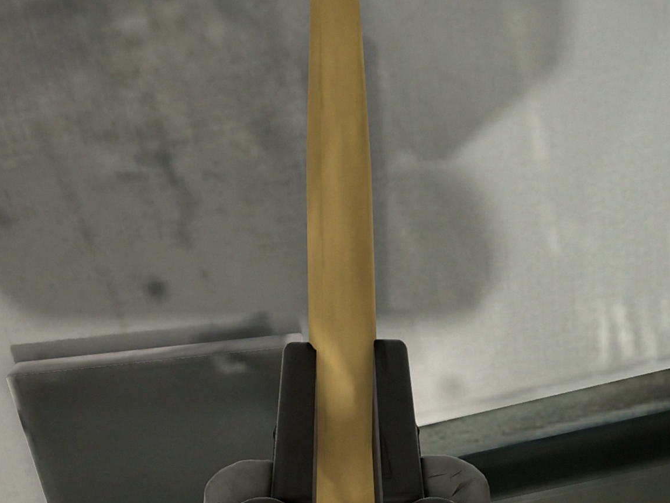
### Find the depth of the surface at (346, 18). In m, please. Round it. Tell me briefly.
Maybe 0.12 meters.

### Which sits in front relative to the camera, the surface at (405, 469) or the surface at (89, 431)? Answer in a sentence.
The closer one is the surface at (405, 469).

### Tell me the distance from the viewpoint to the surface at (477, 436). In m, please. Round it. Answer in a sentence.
It's about 0.28 meters away.

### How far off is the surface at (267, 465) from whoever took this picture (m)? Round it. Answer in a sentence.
That's 0.12 meters.

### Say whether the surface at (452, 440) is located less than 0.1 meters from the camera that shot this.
No.

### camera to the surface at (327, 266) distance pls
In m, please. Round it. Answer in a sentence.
That's 0.13 meters.

